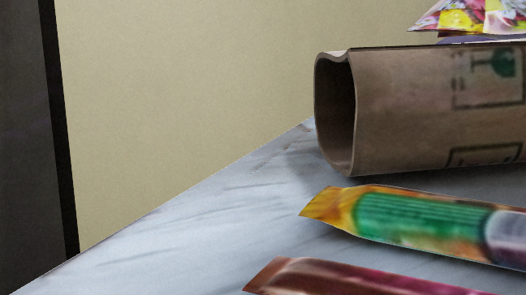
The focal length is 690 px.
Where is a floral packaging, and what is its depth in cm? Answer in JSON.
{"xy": [499, 12], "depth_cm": 73.1}
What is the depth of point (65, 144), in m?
0.645
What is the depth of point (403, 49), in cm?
30.1
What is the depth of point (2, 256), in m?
0.602
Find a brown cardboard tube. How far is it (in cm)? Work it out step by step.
Pixel: (432, 123)
Edge pixels: (466, 42), (473, 165)
Size in pixels = sqrt((473 - 466)^2 + (165 - 42)^2) = 123 px
Real size ≈ 5.6 cm
Depth = focal length * real size / size in pixels = 690 * 5.6 / 123 = 31.4 cm
